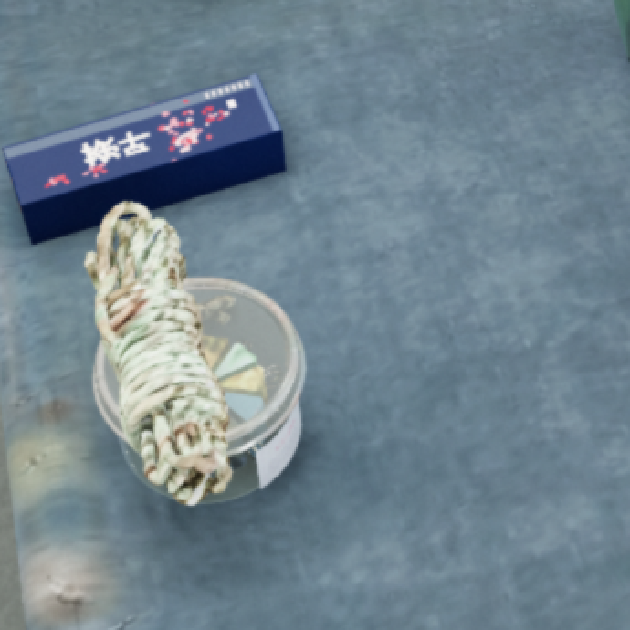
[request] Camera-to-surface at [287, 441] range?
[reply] 75.7 cm
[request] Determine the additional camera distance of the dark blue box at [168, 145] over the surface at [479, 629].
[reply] 14.6 cm
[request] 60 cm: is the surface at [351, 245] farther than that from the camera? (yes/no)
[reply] yes
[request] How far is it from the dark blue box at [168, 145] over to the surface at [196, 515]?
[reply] 22.2 cm
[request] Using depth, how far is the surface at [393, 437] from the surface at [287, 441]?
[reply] 5.8 cm
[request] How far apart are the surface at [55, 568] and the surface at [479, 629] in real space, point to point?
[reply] 20.1 cm
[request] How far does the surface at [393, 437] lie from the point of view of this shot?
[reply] 78.0 cm
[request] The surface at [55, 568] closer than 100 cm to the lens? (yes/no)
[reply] yes
